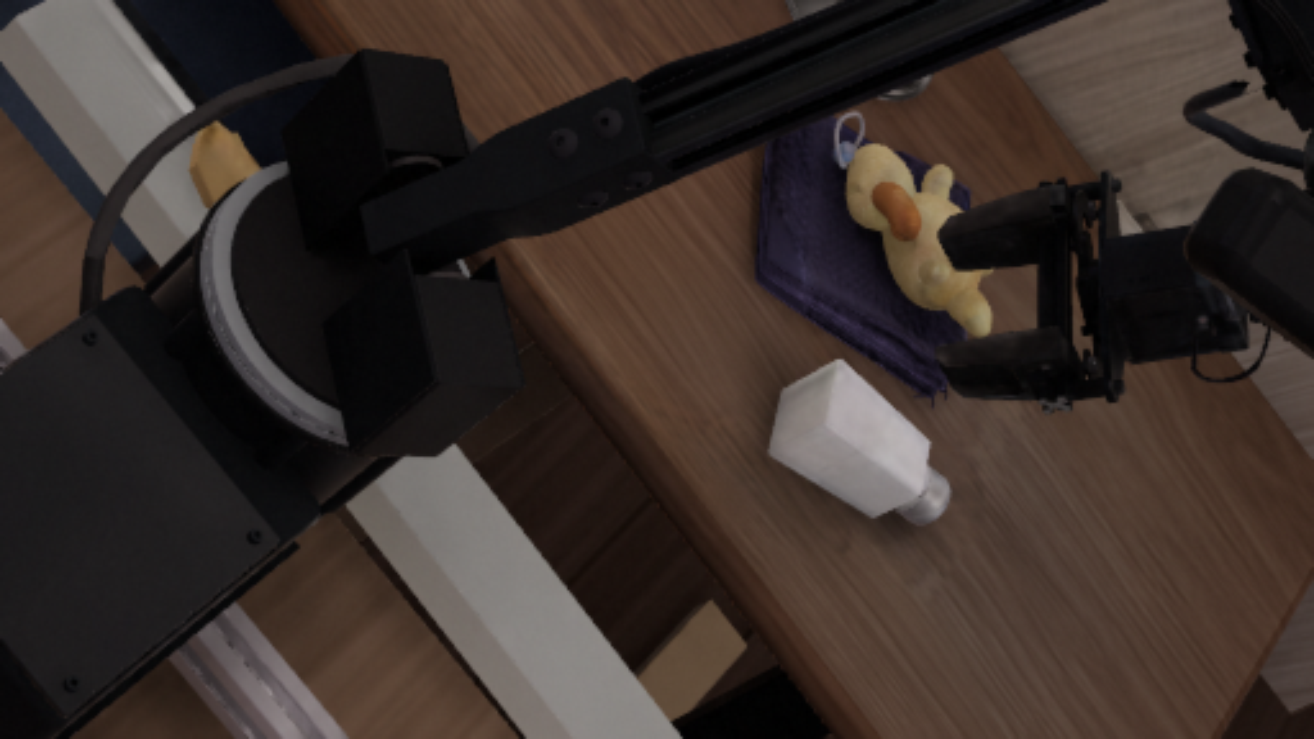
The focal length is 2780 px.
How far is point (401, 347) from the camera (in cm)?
77.3
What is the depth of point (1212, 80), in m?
1.237
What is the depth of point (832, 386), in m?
1.056
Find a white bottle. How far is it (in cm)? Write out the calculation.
Location: (843, 434)
Endpoints: (785, 387), (930, 523)
Size in the image = √((930 − 785)² + (523 − 387)²) = 199 px
Physical size ≈ 7.8 cm
Depth = focal length × physical size ÷ size in the image = 2780 × 7.8 ÷ 199 = 109.0 cm
